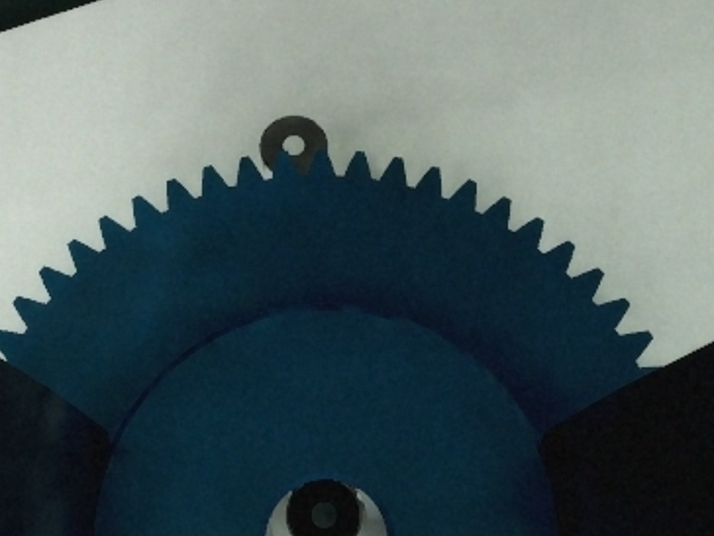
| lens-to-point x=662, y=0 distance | 0.145 meters |
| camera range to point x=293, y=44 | 0.141 meters |
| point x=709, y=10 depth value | 0.145 meters |
